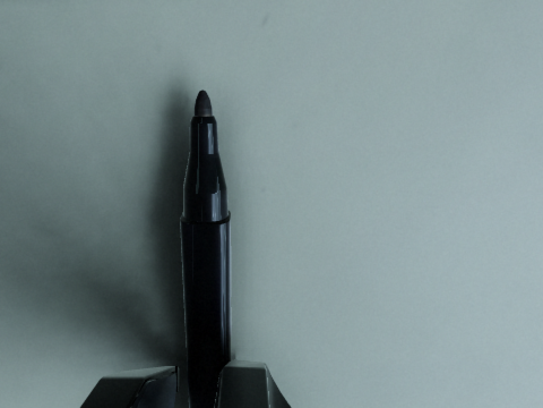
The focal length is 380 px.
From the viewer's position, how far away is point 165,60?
69mm

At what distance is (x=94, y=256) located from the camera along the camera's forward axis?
80 mm

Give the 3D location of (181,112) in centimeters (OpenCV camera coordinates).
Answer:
(-1.8, -1.8, 7.2)

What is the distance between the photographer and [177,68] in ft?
0.229

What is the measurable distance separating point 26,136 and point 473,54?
0.286ft

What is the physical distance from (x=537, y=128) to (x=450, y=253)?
0.097ft

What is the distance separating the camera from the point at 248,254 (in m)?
0.082

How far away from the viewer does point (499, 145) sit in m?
0.078

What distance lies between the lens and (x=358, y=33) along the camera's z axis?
7.0 cm

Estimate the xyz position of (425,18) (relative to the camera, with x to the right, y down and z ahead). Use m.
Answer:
(0.028, -0.033, 0.070)

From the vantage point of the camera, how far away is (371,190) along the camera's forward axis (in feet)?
0.260

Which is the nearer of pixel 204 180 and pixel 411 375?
pixel 204 180

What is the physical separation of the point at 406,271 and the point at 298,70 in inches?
1.93

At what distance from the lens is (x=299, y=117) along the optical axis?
2.91 inches

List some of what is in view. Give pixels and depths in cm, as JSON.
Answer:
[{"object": "black marker", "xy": [212, 187], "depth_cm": 6.7}]

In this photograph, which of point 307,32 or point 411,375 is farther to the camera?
point 411,375

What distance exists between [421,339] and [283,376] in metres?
0.034
